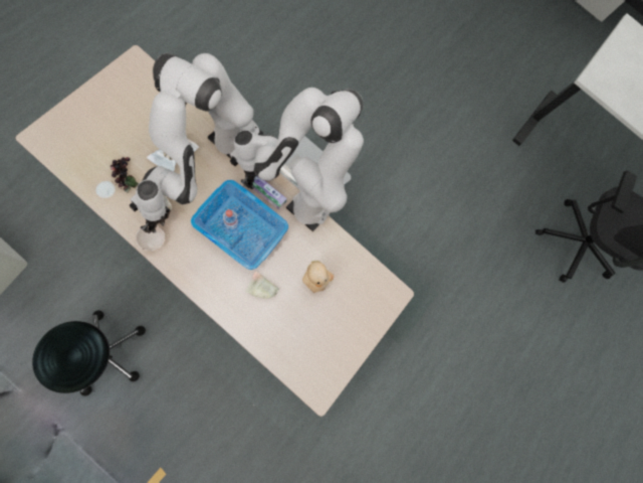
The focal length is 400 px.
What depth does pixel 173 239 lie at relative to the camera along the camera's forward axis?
5.749ft

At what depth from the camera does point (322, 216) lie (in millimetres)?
1861

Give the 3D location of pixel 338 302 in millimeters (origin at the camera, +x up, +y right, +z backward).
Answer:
(-278, 76, -1807)

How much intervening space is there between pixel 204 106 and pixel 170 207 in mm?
676

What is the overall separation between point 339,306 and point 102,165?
123.9 centimetres

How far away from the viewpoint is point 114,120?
1.832 m

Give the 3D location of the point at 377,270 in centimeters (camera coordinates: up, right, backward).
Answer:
(-13.6, 26.4, -187.2)

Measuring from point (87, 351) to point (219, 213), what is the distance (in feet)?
2.933

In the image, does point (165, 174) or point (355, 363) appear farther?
point (355, 363)

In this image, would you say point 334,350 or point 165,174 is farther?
point 334,350

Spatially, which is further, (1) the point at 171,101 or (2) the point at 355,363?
(2) the point at 355,363

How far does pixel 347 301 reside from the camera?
5.956ft

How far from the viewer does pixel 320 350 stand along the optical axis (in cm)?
174.7

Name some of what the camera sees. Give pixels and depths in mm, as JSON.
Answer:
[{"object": "blue basket", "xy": [236, 256], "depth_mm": 1675}, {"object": "green bag", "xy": [259, 291], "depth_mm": 1740}, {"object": "stool", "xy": [72, 363], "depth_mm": 1824}]

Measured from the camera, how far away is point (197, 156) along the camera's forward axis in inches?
73.10

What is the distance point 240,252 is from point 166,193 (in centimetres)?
45.4

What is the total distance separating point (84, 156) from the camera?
69.80 inches

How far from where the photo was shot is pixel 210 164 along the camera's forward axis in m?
1.858
